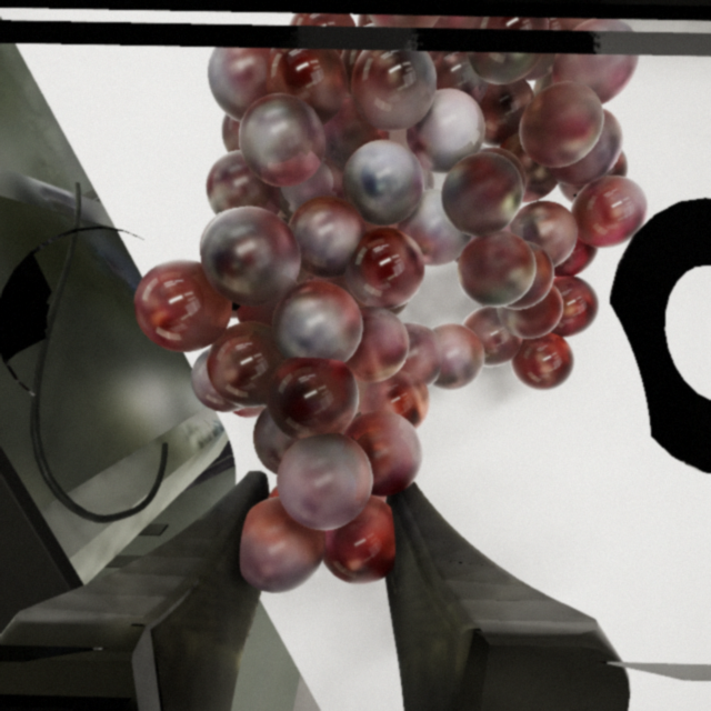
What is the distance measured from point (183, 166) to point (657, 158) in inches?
7.33

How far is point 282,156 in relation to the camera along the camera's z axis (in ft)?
0.336

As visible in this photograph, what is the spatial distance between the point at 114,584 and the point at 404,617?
0.052 m

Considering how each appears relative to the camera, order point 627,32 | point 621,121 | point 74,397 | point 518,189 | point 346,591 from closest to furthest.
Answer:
point 627,32
point 518,189
point 621,121
point 346,591
point 74,397

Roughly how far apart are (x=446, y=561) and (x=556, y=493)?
145mm

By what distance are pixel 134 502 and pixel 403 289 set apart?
1.399 ft

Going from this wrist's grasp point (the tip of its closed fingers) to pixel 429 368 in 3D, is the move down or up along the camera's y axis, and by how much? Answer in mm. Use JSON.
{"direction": "up", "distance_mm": 35}

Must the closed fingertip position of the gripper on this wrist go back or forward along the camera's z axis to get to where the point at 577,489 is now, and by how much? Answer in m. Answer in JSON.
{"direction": "forward", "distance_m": 0.079}

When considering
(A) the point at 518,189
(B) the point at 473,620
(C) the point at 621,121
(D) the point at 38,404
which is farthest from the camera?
(D) the point at 38,404

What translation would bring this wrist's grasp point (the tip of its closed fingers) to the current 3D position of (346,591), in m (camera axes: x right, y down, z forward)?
(0.003, 0.065, 0.088)

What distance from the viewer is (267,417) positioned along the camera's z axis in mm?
108

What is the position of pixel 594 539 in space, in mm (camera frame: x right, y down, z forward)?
(101, 78, 208)

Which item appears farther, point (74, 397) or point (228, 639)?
point (74, 397)

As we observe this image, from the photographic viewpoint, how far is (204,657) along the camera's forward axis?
7.6cm

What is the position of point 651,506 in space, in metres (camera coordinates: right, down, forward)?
(0.123, 0.063, 0.206)

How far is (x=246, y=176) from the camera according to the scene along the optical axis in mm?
115

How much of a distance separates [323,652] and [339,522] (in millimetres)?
162

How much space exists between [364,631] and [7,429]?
0.298 metres

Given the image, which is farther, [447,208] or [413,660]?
[447,208]

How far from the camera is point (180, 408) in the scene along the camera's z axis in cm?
61.6

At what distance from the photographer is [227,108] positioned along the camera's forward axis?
4.39 inches

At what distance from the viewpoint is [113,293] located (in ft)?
1.965

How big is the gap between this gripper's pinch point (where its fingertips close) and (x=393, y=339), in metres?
0.048

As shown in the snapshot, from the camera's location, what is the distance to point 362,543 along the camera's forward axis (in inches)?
3.98

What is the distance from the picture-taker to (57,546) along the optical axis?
0.206 metres

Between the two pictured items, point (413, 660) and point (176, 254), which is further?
point (176, 254)

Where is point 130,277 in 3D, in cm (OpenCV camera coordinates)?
(-30.2, -10.5, 66.4)
